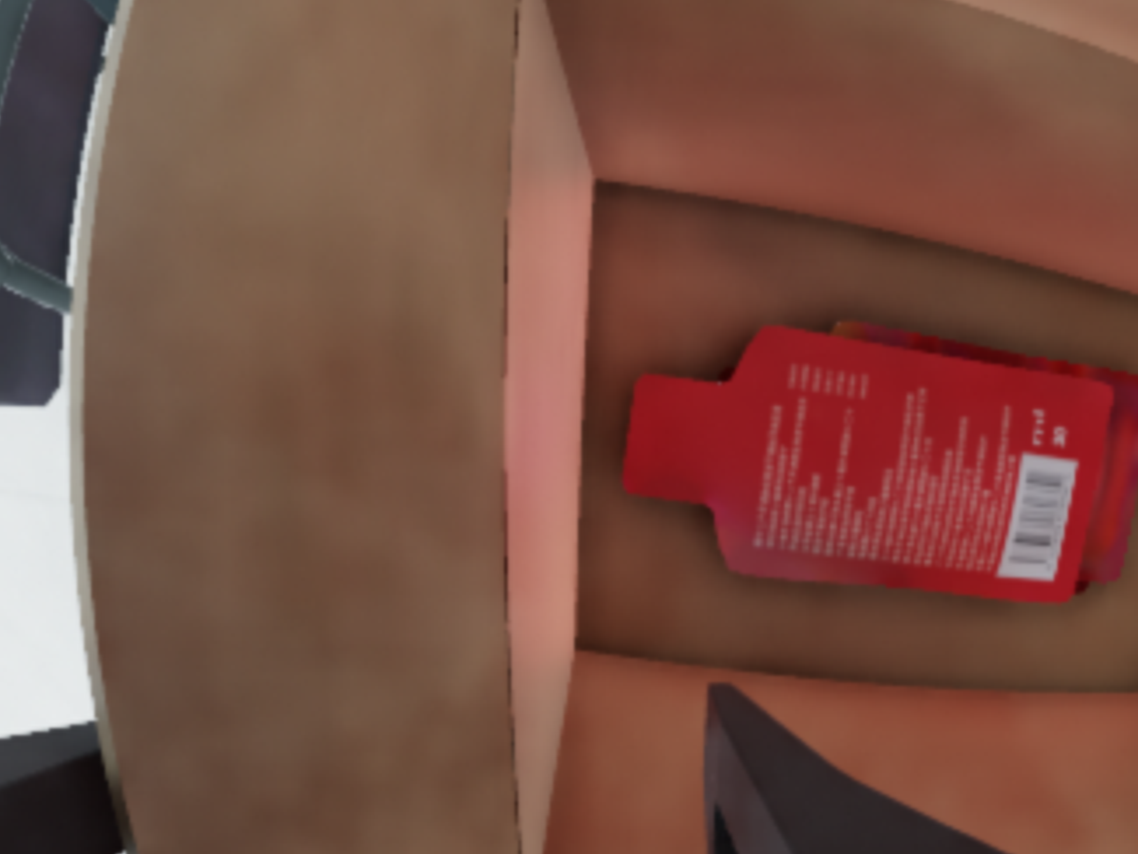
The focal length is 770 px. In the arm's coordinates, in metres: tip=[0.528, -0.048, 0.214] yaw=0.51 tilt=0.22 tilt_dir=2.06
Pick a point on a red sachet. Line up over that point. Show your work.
Red sachet: at (831, 449)
Spot straight below the gripper: (586, 526)
Gap right in the image: about 0.067 m
Gap up in the image: about 0.025 m
Image right, in the arm's axes = (cos(yaw), sin(yaw)) = (cos(0.51), sin(0.51)) = (0.873, 0.488)
Image up, in the arm's axes = (-sin(yaw), cos(yaw)) = (-0.488, 0.873)
Move = gap right * image right + gap up * image up = 0.067 * (0.873, 0.488) + 0.025 * (-0.488, 0.873) = (0.046, 0.055) m
New position = tip + move = (0.528, -0.048) + (0.046, 0.055) = (0.574, 0.007) m
Distance to move = sqrt(0.046^2 + 0.055^2) = 0.072 m
Already lined up (within 0.02 m)? 0.072 >= 0.02, so no
